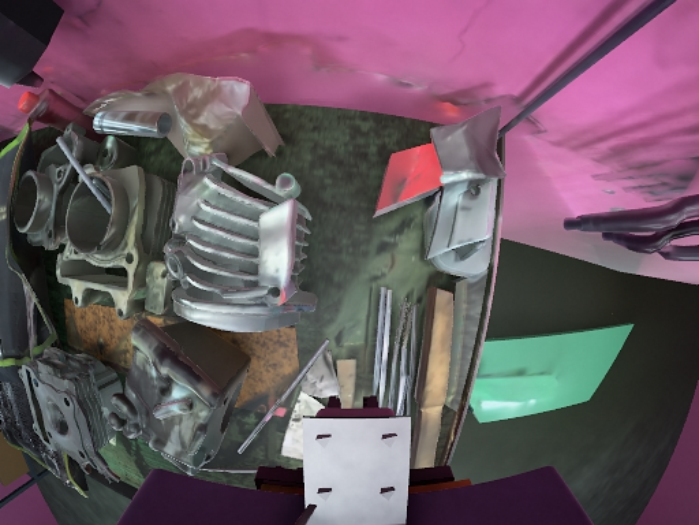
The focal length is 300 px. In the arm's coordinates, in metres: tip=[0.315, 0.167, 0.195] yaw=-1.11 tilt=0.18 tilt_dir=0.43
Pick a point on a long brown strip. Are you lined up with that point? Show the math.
Long brown strip: pixel (449, 308)
Going straight down, the gripper lands at: (350, 350)
Gap right in the picture ≈ 0.079 m
Gap up in the picture ≈ 0.042 m
Picture right, in the arm's axes = (cos(yaw), sin(yaw)) = (cos(-1.11), sin(-1.11)) = (0.445, -0.896)
Picture up, in the arm's axes = (-sin(yaw), cos(yaw)) = (0.896, 0.445)
Move = gap right × picture right + gap up × picture up = 0.079 × (0.445, -0.896) + 0.042 × (0.896, 0.445) = (0.073, -0.052) m
New position = tip + move = (0.315, 0.167) + (0.073, -0.052) = (0.388, 0.115) m
Length of the move = √(0.073² + (-0.052)²) = 0.090 m
Lined up (within 0.02 m)? 0.090 ≥ 0.02, so no
